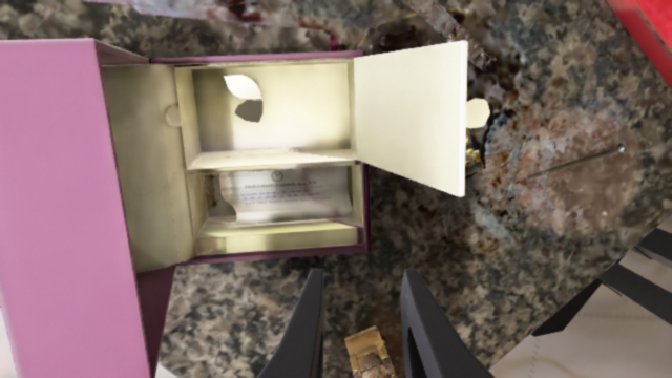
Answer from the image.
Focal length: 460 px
By my estimate, the point at (110, 83) is 0.22 metres from the camera.
The image puts the point at (269, 44) at a depth of 0.28 metres.
The distance from the point at (538, 237) to the point at (416, 142) is 0.18 metres.
The Euclidean distance from the point at (166, 193) to the point at (492, 362) measures 0.26 metres.
The distance from the point at (436, 28) to the point at (269, 44) is 0.10 metres.
By my estimate, the point at (492, 362) is 0.34 metres from the camera.
